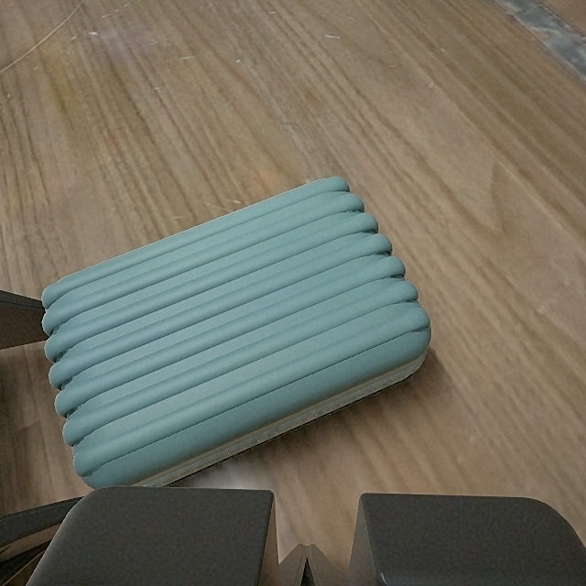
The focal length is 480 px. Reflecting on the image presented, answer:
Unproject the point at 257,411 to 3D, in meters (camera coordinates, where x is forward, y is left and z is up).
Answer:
(0.138, 0.010, -0.034)

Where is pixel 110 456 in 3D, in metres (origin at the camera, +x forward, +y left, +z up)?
(0.132, 0.050, -0.045)

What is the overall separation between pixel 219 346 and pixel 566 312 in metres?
0.138

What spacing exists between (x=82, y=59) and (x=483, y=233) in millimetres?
244

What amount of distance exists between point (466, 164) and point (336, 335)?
129 millimetres

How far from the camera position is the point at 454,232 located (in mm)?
208

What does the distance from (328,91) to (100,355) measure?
0.601 ft

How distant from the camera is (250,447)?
162 millimetres

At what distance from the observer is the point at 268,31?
10.94 inches

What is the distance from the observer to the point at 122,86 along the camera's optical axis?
0.266 metres

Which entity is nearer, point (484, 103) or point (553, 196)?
point (553, 196)

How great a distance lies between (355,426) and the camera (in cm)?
17.5

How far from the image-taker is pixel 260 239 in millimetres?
159

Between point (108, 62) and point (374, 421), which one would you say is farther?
point (108, 62)

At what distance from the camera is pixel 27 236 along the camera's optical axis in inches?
8.83

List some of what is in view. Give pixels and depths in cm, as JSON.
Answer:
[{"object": "teal case", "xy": [192, 366], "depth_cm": 14.1}]

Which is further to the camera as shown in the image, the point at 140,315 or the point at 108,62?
the point at 108,62

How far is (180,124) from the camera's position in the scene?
9.83 inches
